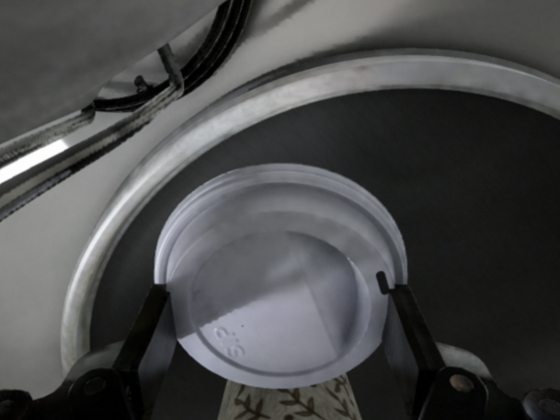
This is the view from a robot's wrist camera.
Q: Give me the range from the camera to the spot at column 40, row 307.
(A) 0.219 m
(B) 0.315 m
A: B
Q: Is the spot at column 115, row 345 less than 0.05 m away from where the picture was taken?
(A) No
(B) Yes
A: A
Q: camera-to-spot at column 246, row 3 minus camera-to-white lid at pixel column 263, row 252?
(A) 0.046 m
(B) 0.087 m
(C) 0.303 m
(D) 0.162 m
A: B
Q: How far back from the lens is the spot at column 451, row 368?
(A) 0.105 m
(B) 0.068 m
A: A
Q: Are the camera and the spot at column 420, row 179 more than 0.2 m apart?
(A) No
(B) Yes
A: B
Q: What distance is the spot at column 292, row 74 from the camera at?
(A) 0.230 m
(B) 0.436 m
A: A
